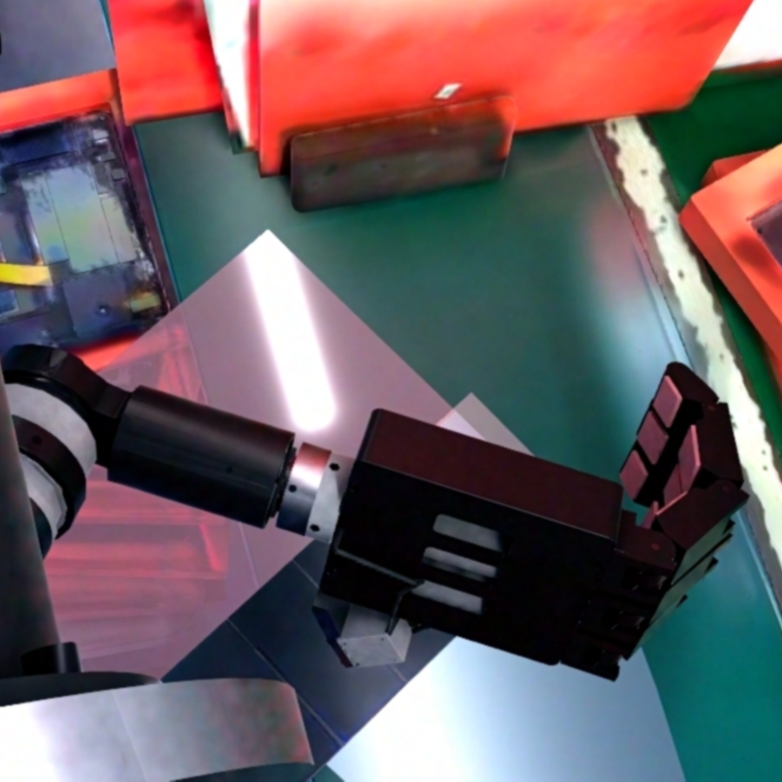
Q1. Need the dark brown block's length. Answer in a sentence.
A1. It's 154 millimeters long.

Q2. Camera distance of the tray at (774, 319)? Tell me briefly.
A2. Close to 1007 millimeters.

